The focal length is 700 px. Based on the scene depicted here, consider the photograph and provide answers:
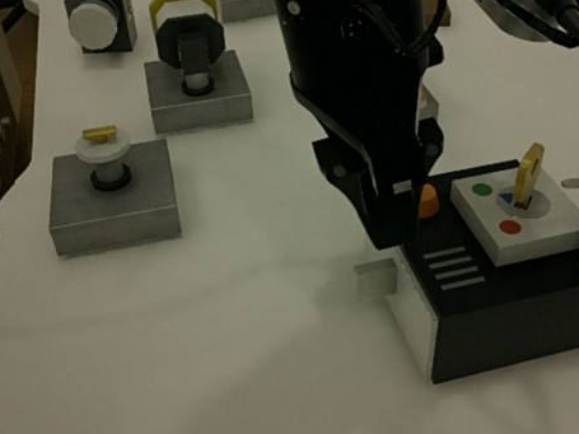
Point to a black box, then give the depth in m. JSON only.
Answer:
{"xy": [500, 285], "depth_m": 0.367}

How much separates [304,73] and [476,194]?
0.155 metres

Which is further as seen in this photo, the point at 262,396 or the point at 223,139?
the point at 223,139

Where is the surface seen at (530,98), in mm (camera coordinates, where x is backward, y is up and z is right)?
(-607, 104, 212)

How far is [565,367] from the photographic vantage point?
1.297 ft

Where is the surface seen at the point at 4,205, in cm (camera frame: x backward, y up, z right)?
(-52.7, 0.9, -21.1)

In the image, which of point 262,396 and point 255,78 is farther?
point 255,78

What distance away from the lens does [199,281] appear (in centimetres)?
45.9

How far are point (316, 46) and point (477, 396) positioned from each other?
0.216 metres

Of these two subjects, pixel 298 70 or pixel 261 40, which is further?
pixel 261 40

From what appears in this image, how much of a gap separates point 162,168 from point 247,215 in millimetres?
70

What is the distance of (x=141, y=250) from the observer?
0.484 m

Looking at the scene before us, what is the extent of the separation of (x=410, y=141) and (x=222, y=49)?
1.139ft

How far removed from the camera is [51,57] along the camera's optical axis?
70.2 centimetres

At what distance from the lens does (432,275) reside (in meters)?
0.375

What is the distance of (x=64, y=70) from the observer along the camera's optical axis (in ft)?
2.233

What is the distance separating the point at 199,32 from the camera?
0.562 metres

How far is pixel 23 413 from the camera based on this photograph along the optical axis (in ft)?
1.285

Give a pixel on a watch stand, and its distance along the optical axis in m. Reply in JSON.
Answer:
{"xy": [177, 94], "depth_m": 0.584}
